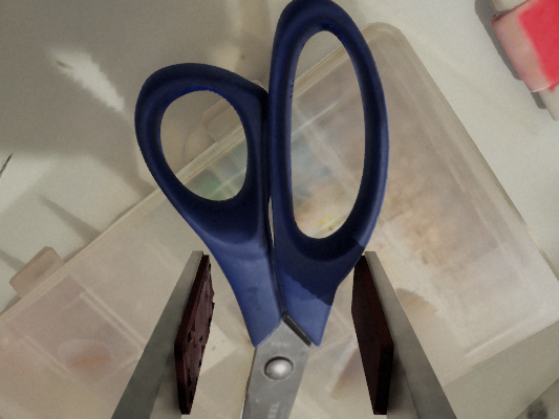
The 3D distance between the pink thread spool at (x=542, y=32) and the blue handled scissors at (x=276, y=308) comes to 0.122 m.
The pink thread spool at (x=542, y=32) lies at roughly 0.154 m from the camera.
The estimated distance from the spot at pixel (x=270, y=180) to the spot at pixel (x=239, y=82) is 0.028 m.
